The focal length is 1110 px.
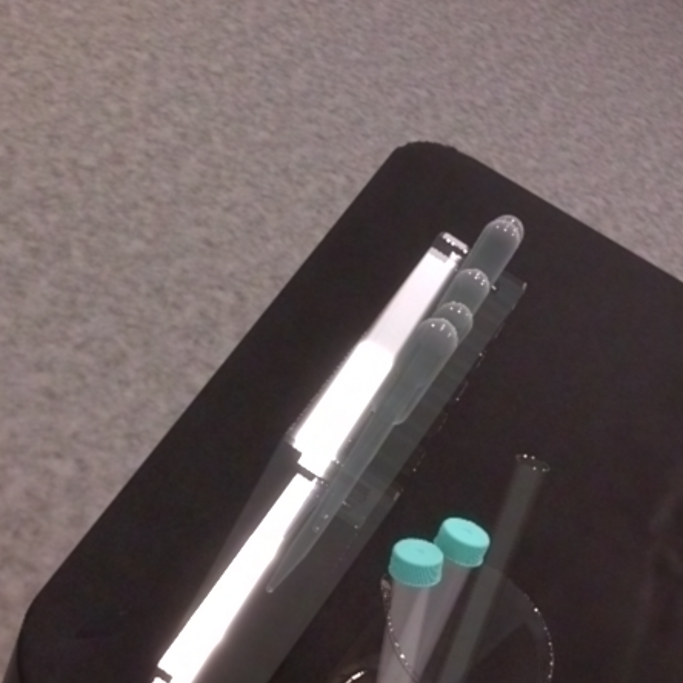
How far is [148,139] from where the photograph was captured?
6.598ft

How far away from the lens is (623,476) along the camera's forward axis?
0.717 metres

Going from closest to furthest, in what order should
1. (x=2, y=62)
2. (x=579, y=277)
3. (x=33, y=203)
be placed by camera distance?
(x=579, y=277), (x=33, y=203), (x=2, y=62)

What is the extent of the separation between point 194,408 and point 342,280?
169mm

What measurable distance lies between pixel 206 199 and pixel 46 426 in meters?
0.612

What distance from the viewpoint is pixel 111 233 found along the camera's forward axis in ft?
5.925

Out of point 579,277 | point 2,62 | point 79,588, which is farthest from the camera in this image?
point 2,62

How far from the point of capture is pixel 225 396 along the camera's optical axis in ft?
2.082

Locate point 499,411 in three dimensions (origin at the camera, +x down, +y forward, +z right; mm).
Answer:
(45, 714, 101)

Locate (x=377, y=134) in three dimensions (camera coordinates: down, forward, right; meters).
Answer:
(-0.425, 2.308, 0.074)

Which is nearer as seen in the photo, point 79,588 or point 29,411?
point 79,588

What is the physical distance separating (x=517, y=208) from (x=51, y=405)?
2.808ft

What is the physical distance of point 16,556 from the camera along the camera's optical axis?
1.345m

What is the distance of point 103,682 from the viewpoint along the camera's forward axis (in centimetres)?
48.8

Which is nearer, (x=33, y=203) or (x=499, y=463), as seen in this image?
(x=499, y=463)

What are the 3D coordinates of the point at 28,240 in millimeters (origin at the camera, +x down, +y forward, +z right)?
(-157, 1723, -487)

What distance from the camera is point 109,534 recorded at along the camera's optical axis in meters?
0.543

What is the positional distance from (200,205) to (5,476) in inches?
27.19

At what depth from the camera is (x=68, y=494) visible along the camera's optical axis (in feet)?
4.704

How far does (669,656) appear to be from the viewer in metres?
0.626

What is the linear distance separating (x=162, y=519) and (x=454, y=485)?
184mm

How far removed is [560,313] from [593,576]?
0.230m

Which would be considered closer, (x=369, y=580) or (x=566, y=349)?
(x=369, y=580)
